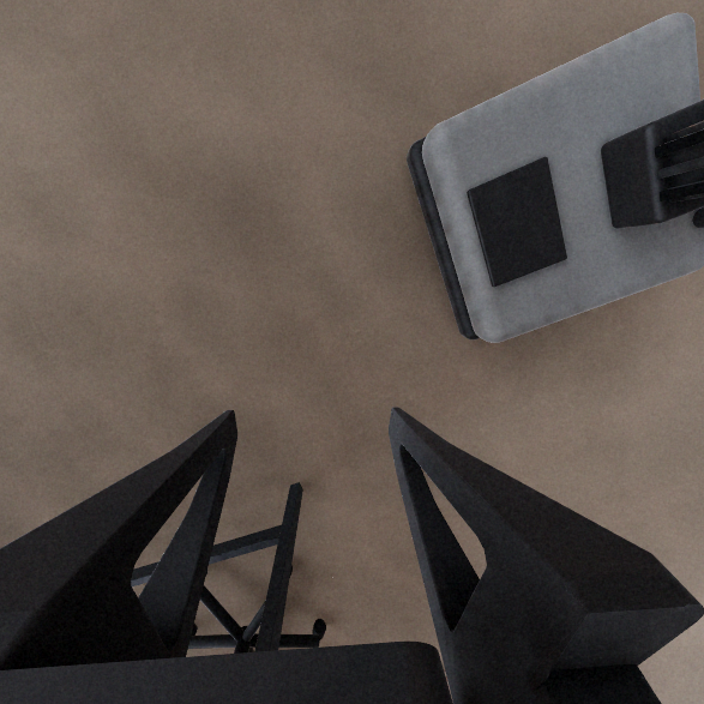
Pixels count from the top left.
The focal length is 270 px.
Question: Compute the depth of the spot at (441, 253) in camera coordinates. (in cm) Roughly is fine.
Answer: Around 65 centimetres

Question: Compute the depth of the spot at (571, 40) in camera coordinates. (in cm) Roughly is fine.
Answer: Around 60 centimetres

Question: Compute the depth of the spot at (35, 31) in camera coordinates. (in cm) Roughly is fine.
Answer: Around 50 centimetres

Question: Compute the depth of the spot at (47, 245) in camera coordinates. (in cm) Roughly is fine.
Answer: Around 65 centimetres

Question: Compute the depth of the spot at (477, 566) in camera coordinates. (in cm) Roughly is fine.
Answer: Around 112 centimetres

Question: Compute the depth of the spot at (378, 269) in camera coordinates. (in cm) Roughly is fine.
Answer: Around 73 centimetres

